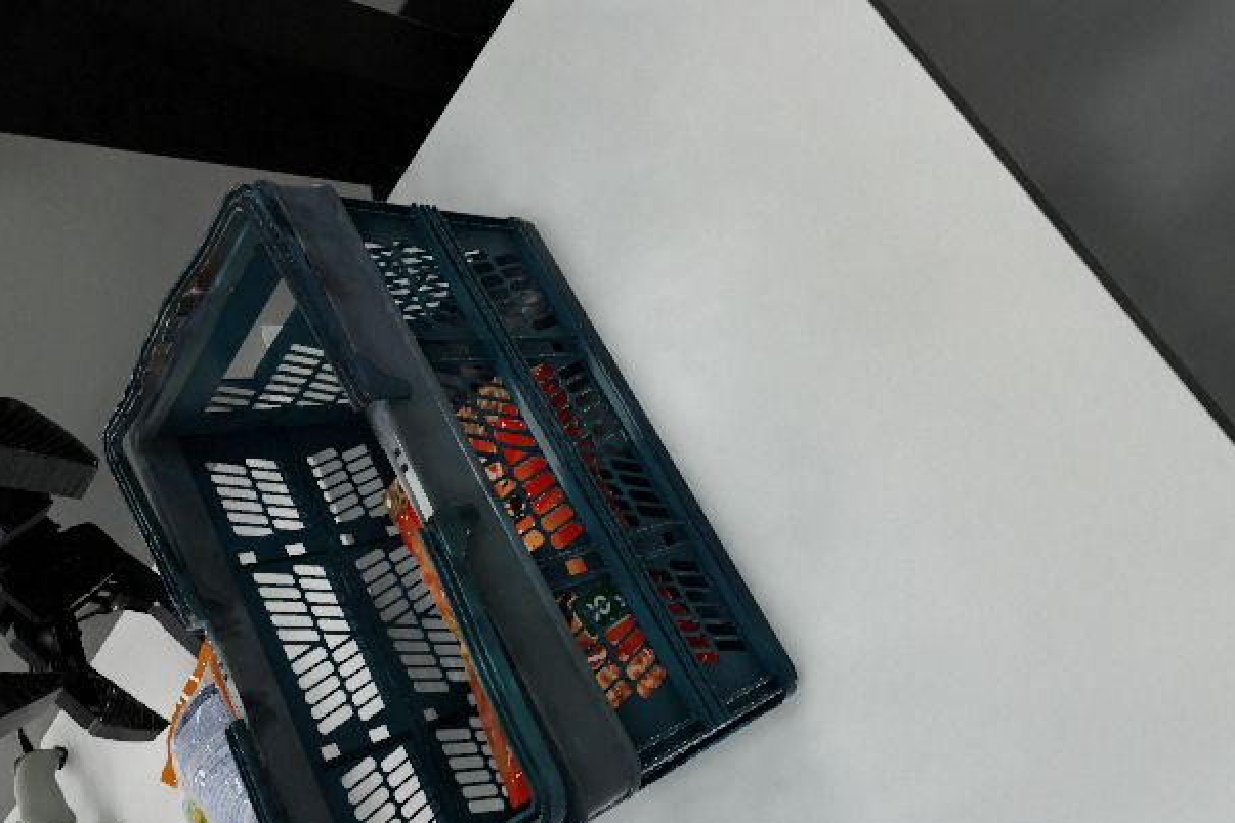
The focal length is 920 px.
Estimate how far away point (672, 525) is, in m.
0.449
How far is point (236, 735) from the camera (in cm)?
44.1
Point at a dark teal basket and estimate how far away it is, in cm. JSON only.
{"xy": [328, 285], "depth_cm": 38.3}
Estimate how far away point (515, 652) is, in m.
0.333
